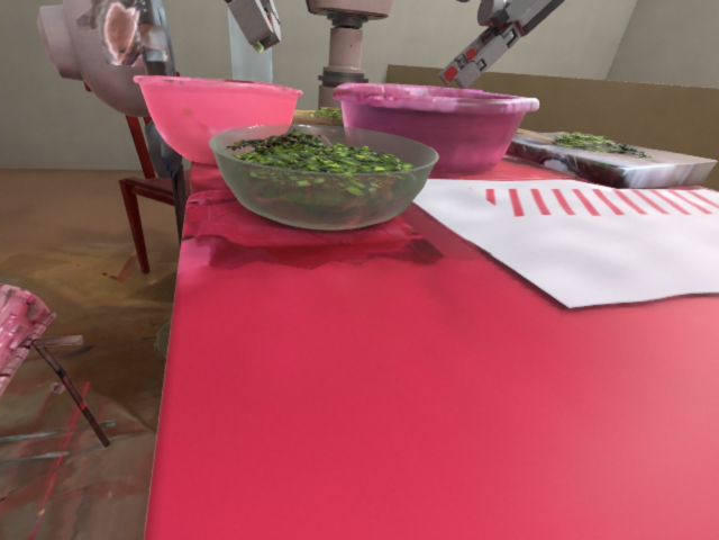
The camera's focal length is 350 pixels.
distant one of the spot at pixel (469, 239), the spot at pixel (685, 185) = the spot at pixel (685, 185)
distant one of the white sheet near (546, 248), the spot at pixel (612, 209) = the spot at pixel (612, 209)
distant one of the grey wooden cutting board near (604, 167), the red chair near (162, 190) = the red chair
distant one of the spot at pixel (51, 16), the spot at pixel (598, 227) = the spot at pixel (51, 16)
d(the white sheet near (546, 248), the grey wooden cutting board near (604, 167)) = 0.361 m
